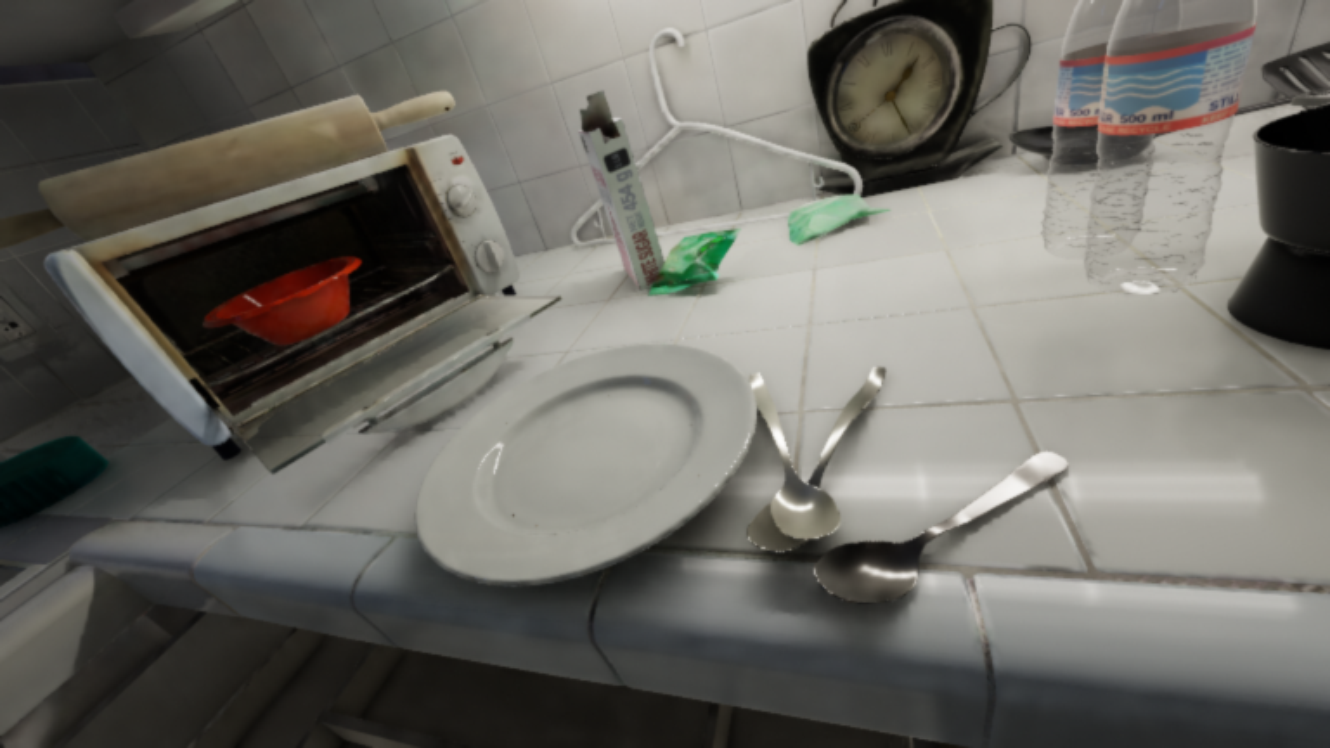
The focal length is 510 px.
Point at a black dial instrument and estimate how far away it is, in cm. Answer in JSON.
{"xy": [889, 77], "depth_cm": 54.3}
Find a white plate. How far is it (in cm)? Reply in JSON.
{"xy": [690, 411], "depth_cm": 32.4}
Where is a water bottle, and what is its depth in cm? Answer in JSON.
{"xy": [1155, 44], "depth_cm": 25.1}
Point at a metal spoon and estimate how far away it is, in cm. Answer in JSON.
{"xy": [899, 563], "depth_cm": 20.8}
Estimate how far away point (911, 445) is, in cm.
26.3
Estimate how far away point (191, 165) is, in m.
0.465
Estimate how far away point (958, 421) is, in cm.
26.8
